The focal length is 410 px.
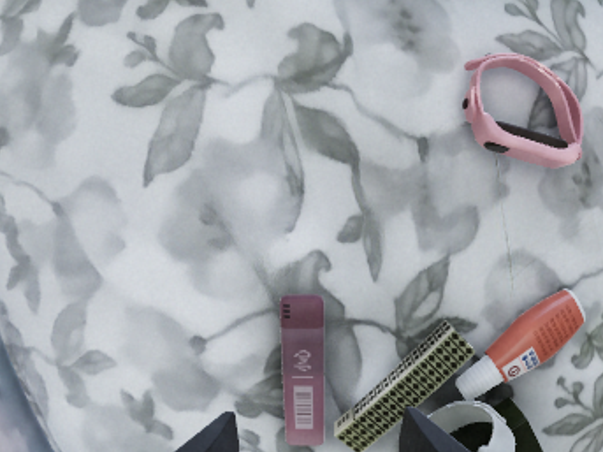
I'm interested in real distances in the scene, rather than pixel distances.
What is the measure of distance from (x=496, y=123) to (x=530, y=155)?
21 mm

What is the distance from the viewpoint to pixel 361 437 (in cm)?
17.8

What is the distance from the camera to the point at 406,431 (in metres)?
0.09

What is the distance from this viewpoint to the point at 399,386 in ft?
0.57

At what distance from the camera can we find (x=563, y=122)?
16.3 cm

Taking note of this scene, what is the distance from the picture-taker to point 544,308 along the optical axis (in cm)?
16.9

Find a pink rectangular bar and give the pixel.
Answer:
[299, 393]

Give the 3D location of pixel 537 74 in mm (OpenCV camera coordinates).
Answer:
(110, -77, 164)

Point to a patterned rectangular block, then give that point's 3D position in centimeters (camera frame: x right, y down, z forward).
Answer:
(443, 338), at (6.5, 5.0, 17.2)

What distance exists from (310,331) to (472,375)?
82mm

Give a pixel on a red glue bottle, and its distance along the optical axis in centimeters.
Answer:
[547,336], 16.5 centimeters

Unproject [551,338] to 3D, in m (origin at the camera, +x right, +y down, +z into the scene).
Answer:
(0.121, 0.051, 0.165)

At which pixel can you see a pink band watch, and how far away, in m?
(484,132), 0.163 m

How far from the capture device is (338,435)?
0.18 metres

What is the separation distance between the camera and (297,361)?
18.1 cm

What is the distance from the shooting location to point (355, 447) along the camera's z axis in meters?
0.18
